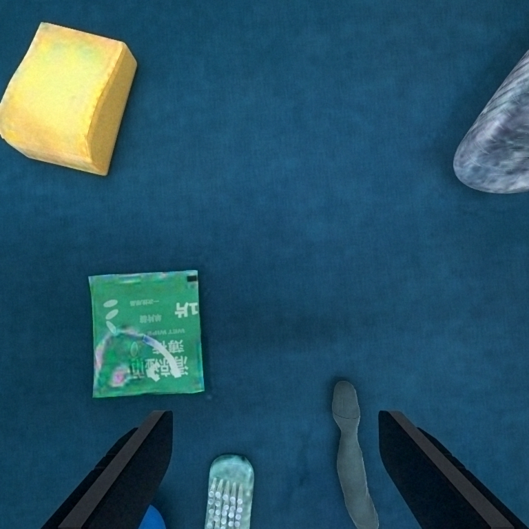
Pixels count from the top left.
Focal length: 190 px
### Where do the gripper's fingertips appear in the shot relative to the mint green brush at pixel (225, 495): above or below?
above

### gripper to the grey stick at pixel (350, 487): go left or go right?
right

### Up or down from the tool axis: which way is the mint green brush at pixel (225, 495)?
down

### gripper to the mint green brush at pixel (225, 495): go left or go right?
left

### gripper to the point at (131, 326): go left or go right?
left

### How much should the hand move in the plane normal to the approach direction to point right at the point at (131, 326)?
4.4 inches to the left, 0.9 inches up

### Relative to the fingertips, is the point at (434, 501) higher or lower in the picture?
lower

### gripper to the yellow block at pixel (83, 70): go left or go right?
left

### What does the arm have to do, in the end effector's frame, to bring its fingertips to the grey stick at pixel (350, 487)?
2.3 inches to the right, 3.6 inches down, 2.3 inches forward

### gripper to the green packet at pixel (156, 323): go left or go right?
left

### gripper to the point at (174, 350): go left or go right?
left

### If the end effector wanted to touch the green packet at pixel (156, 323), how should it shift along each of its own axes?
3.6 inches to the left, 1.0 inches up, 2.6 inches forward

